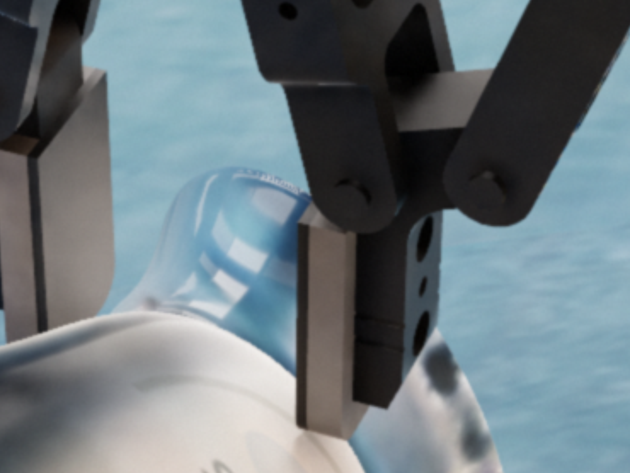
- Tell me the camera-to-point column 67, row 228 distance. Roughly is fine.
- 48 cm
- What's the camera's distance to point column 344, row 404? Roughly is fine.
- 47 cm
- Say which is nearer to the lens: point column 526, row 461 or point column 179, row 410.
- point column 179, row 410
